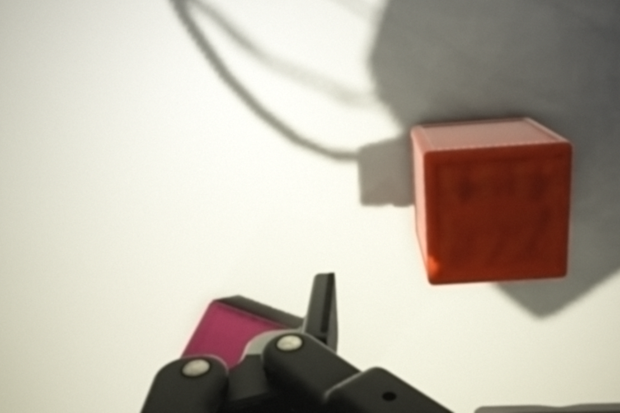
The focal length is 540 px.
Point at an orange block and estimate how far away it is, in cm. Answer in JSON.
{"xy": [467, 187], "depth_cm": 19.2}
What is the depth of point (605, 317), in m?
0.27
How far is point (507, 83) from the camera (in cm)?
23.3
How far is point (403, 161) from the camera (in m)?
0.24
